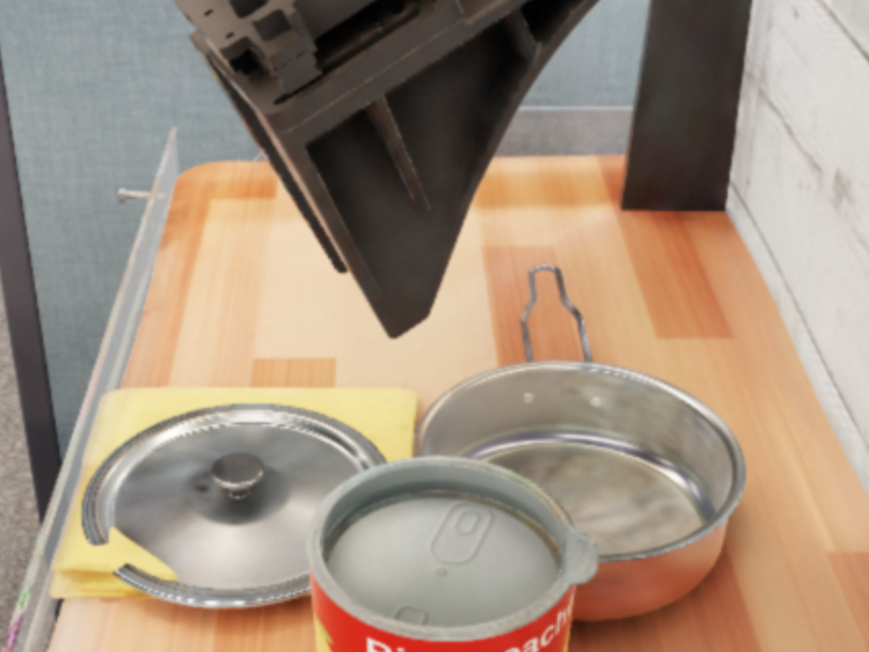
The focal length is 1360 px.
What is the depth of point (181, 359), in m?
0.501
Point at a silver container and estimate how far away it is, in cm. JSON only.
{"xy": [611, 462], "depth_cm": 43.8}
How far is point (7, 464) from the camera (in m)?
1.312
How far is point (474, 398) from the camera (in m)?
0.433
